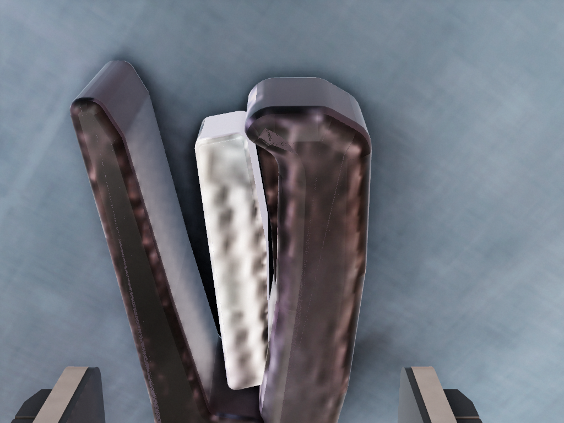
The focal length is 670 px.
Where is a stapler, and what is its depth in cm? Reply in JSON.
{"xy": [183, 347], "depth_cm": 14.3}
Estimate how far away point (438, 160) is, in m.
0.156
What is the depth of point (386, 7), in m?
0.140
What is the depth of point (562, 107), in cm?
15.1
